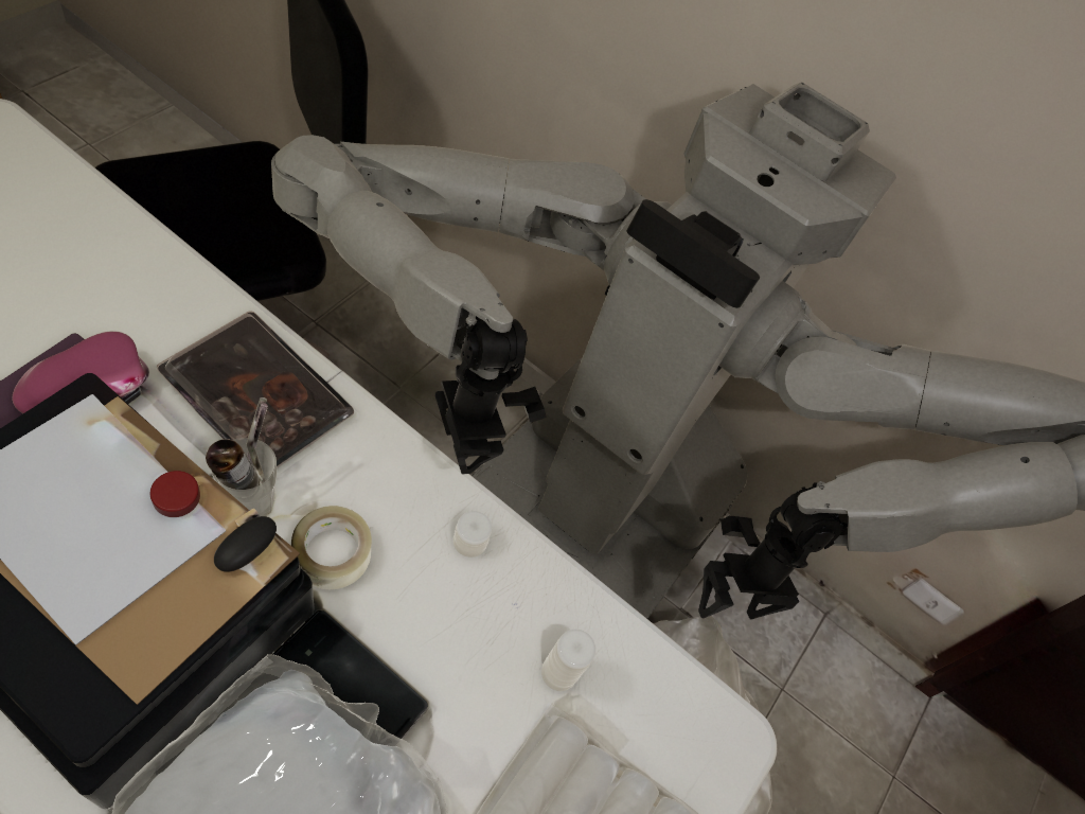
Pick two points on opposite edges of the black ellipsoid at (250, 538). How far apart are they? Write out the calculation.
True span ≈ 8.8 cm
Edges: (217, 567), (273, 520)
Span in the image = sqrt((273 - 217)^2 + (567 - 520)^2) = 73 px
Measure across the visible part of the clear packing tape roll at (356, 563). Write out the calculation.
True span ≈ 12.1 cm
Edges: (318, 508), (350, 584)
Span in the image = sqrt((350 - 318)^2 + (584 - 508)^2) = 82 px
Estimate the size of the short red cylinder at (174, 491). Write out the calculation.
True span ≈ 6.2 cm
Edges: (167, 471), (182, 515)
Span in the image = sqrt((182 - 167)^2 + (515 - 471)^2) = 46 px
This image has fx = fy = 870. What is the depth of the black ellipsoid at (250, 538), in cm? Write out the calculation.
Depth = focal length * true span / span in the image = 870 * 8.8 / 73 = 104.9 cm
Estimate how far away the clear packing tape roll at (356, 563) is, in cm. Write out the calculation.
Depth = focal length * true span / span in the image = 870 * 12.1 / 82 = 128.4 cm
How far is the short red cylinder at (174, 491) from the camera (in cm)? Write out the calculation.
Depth = focal length * true span / span in the image = 870 * 6.2 / 46 = 117.3 cm
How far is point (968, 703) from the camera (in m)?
2.15
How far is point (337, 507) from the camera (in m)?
1.29
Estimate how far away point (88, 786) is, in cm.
98.4
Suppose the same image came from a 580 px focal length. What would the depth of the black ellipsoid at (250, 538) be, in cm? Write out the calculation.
Depth = focal length * true span / span in the image = 580 * 8.8 / 73 = 69.9 cm
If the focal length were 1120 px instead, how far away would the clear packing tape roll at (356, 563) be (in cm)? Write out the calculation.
Depth = focal length * true span / span in the image = 1120 * 12.1 / 82 = 165.3 cm
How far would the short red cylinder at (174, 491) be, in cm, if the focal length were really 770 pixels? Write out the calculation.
Depth = focal length * true span / span in the image = 770 * 6.2 / 46 = 103.8 cm
